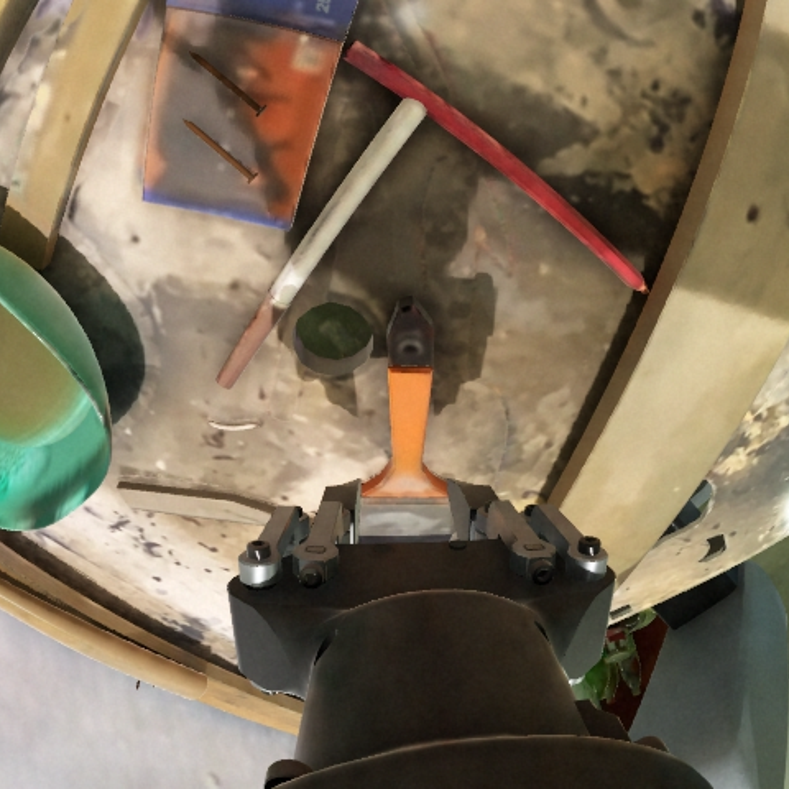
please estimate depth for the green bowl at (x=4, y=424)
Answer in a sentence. The camera is separated from the green bowl by 25.9 centimetres.
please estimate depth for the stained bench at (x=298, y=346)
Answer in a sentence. The camera is separated from the stained bench at (x=298, y=346) by 25.8 centimetres.
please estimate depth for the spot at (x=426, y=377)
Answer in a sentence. The camera is separated from the spot at (x=426, y=377) by 24.3 centimetres.
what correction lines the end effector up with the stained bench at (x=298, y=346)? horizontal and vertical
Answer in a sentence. Depth aside, aligning with the stained bench at (x=298, y=346) needs a move of 5.1 centimetres left and 5.9 centimetres up.
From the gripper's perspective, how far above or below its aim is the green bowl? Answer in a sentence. In the gripper's frame, the green bowl sits relative to its pointing line, up or down, at 1.9 centimetres up.
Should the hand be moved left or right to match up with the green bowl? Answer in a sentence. The side of the gripper that the green bowl is on is the left.
